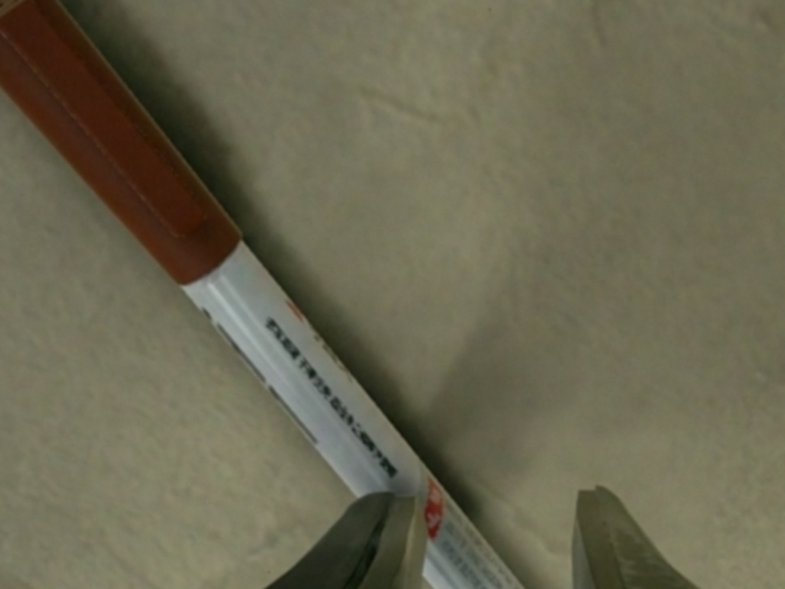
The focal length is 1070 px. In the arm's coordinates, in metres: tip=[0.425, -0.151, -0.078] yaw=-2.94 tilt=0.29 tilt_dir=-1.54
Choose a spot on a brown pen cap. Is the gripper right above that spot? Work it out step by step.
Brown pen cap: at (144, 170)
Spot straight below the gripper: (486, 388)
Offset right in the image ≈ -0.040 m
Offset up in the image ≈ 0.042 m
Image right, in the arm's axes = (cos(yaw), sin(yaw)) = (cos(-2.94), sin(-2.94)) = (-0.980, -0.200)
Image up, in the arm's axes = (-sin(yaw), cos(yaw)) = (0.200, -0.980)
Move = offset right × image right + offset up × image up = -0.040 × (-0.980, -0.200) + 0.042 × (0.200, -0.980) = (0.048, -0.033) m
Goal = tip + move = (0.425, -0.151) + (0.048, -0.033) = (0.473, -0.184) m
Length of the move = √(0.048² + (-0.033)²) = 0.058 m
Lined up (within 0.02 m)? 0.058 ≥ 0.02, so no
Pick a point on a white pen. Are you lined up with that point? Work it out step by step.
White pen: at (359, 450)
Spot straight below the gripper: (486, 388)
Offset right in the image ≈ -0.018 m
Offset up in the image ≈ -0.001 m
Image right, in the arm's axes = (cos(yaw), sin(yaw)) = (cos(-2.94), sin(-2.94)) = (-0.980, -0.200)
Image up, in the arm's axes = (-sin(yaw), cos(yaw)) = (0.200, -0.980)
Move = offset right × image right + offset up × image up = -0.018 × (-0.980, -0.200) + (-0.001) × (0.200, -0.980) = (0.017, 0.005) m
Goal = tip + move = (0.425, -0.151) + (0.017, 0.005) = (0.442, -0.146) m
Length of the move = √(0.017² + 0.005²) = 0.018 m
Lined up (within 0.02 m)? 0.018 < 0.02, so yes
